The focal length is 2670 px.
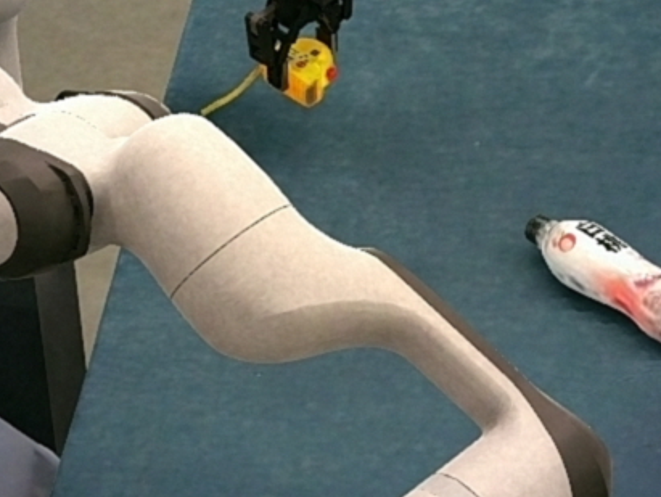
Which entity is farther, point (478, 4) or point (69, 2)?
point (69, 2)

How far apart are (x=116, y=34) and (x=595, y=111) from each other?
5.295ft

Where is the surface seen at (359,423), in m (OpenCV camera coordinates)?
(0.027, 0.165, 2.514)

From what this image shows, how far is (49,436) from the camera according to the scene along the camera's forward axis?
286.5cm

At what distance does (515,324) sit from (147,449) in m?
0.389

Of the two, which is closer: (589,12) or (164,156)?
(164,156)

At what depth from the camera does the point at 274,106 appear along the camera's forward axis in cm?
290.4

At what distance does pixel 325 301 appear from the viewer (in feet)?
6.132

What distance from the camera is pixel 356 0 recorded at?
3058 millimetres

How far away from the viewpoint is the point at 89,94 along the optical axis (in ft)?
6.629

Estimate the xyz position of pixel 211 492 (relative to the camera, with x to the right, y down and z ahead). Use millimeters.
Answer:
(-109, 223, 2449)

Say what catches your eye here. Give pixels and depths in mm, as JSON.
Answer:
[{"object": "bottle", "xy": [605, 269], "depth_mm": 2591}]

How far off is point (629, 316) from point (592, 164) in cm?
26.8

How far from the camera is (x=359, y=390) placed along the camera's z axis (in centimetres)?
255.0

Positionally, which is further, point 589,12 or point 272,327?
point 589,12

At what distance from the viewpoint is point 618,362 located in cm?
257.0

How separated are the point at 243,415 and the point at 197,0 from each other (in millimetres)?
701

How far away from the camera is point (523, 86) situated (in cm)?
292.1
